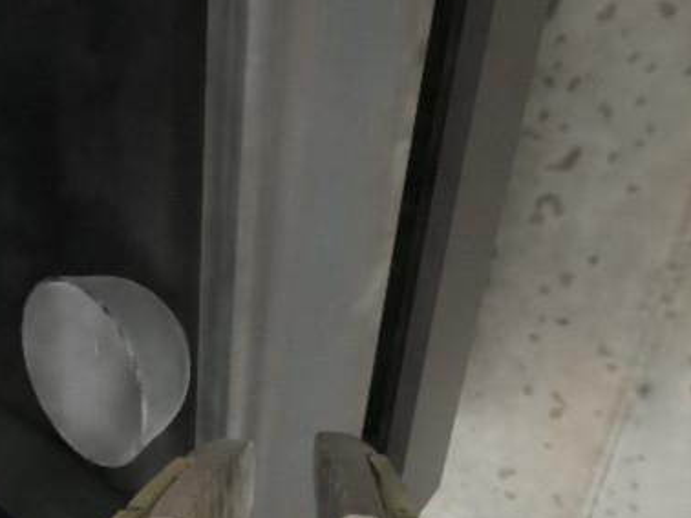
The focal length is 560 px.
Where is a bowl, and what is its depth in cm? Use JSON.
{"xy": [97, 352], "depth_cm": 42.3}
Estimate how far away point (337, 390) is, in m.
0.319
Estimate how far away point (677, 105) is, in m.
0.528
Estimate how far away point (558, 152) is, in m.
0.596
